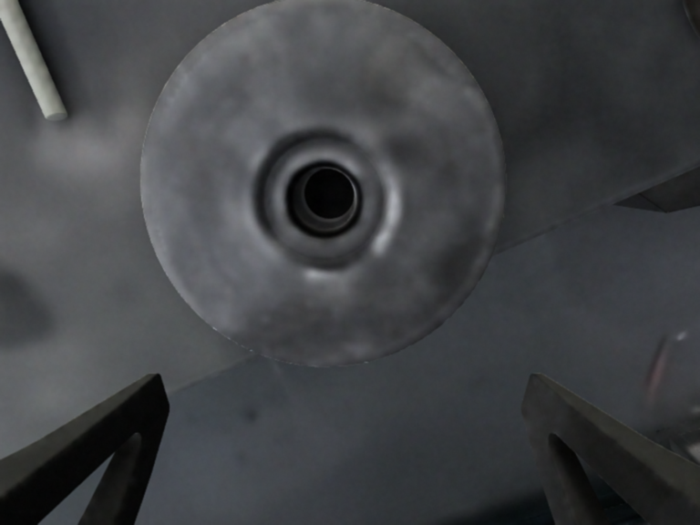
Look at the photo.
Follow the gripper's pointing line: does it get within 2.9 centimetres of the grey wheel at x=214, y=233? Reply YES or NO.
NO
Is the surface at x=46, y=230 leftward or rightward of the gripper?
left
How far in the gripper's pointing direction does the surface at x=46, y=230 lie beyond the fingertips?
5.7 centimetres
Should the end effector go left or right so it's aligned with the surface at x=47, y=183?
left
The surface at x=5, y=127: nearer than 30 centimetres to the end effector's fingertips? Reply YES or NO.
YES
Looking at this wrist-camera photo, should the end effector go up or down to be pointed right at the surface at x=47, y=183?
up
